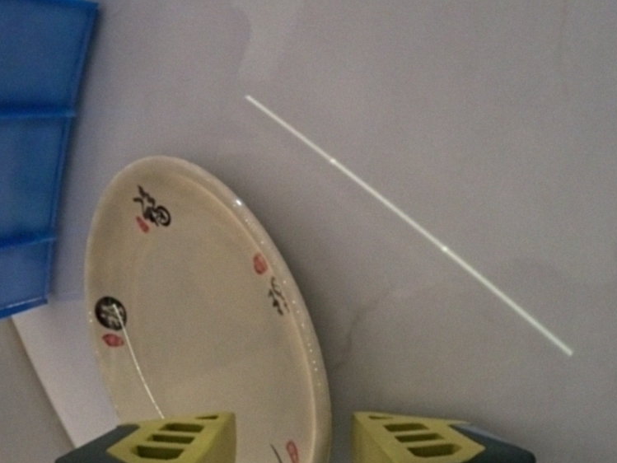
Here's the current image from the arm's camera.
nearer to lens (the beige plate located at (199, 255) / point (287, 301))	point (287, 301)
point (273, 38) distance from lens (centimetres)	14.7
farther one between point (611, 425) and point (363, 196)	point (363, 196)
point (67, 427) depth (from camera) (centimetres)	34.9
